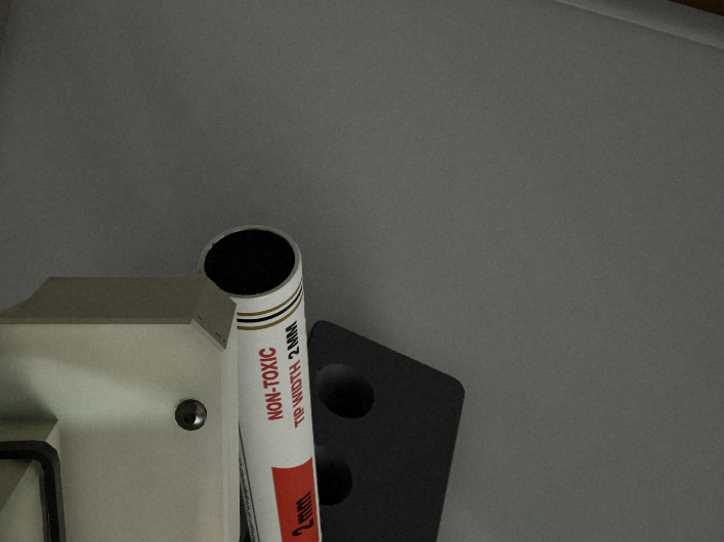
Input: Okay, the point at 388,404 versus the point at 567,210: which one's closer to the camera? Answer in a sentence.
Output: Comparing the point at 388,404 with the point at 567,210, the nearer to the camera is the point at 388,404.
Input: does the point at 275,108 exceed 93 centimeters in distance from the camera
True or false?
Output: false
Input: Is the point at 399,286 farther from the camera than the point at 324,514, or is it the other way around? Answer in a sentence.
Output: Checking the point at 399,286 against the point at 324,514, the farther from the camera turns out to be the point at 399,286.
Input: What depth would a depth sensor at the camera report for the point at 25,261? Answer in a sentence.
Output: From the look of it, the point at 25,261 is 31.5 centimeters from the camera.
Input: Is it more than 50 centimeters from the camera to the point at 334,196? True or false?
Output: false
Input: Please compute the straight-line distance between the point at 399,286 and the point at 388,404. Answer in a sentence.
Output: The distance of the point at 399,286 from the point at 388,404 is about 7.6 centimeters.
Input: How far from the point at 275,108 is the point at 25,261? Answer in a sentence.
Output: In the real scene, the point at 25,261 and the point at 275,108 are separated by 11.5 centimeters, point to point.
